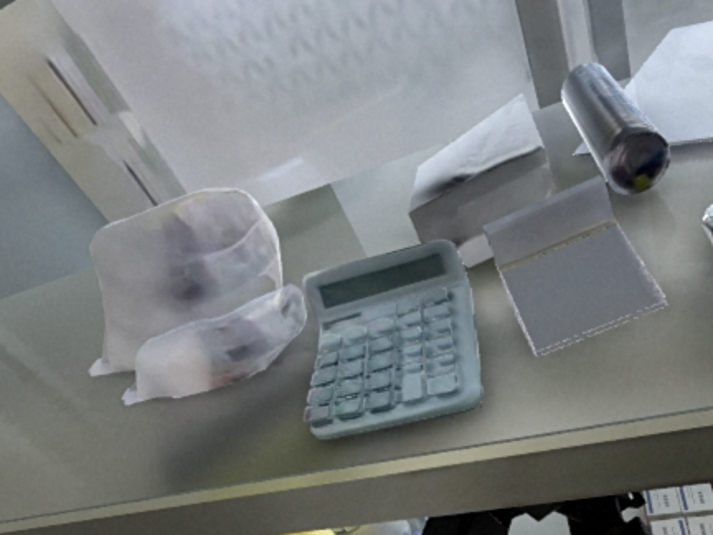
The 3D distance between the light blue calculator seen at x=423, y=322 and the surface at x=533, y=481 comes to 13.8 cm.
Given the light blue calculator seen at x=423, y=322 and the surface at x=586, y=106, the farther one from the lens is the surface at x=586, y=106.
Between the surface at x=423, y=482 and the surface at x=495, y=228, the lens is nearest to the surface at x=423, y=482.
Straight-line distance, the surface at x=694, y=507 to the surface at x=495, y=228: 47.0 cm.
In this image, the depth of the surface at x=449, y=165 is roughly 48.4 cm.
